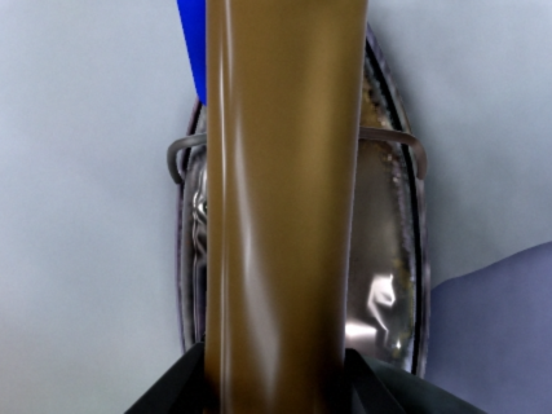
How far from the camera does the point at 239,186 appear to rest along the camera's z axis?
0.266ft

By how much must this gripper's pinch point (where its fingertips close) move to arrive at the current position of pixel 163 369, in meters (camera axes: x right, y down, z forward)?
(-0.054, 0.041, 0.116)

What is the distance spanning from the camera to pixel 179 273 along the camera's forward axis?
0.667 feet

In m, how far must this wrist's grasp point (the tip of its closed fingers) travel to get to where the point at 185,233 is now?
0.080

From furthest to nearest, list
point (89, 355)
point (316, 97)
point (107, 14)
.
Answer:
point (89, 355), point (107, 14), point (316, 97)

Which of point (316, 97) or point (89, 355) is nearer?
point (316, 97)

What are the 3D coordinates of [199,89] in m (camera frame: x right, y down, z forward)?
(-0.016, -0.025, 0.100)

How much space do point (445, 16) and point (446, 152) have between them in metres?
0.055

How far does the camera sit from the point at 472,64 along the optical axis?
0.618 ft

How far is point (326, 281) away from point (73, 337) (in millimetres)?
190

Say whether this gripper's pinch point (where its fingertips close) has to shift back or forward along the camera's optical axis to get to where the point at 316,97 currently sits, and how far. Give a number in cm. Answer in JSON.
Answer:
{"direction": "back", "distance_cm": 3.3}

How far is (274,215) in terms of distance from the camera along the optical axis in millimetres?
81

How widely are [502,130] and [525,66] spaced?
0.026 meters

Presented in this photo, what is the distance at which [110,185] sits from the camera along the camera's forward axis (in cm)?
21.7

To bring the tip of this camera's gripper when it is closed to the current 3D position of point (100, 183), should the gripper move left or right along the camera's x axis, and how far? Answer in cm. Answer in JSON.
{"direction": "left", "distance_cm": 8.2}

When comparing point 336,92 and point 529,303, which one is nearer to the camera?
point 336,92

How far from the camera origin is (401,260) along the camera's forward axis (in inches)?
6.51

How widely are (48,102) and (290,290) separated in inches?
7.18

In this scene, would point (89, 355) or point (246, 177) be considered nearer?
point (246, 177)

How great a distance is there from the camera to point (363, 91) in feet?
0.525

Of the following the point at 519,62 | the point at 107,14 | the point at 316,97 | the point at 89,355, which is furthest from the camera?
the point at 89,355

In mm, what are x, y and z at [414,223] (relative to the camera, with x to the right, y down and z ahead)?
(58, 7, 192)

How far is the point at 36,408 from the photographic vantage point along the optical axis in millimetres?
238

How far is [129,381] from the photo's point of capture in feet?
0.751

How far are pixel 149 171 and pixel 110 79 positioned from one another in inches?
1.75

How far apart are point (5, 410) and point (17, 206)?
108 mm

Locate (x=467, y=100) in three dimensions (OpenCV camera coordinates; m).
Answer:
(0.079, -0.044, 0.191)
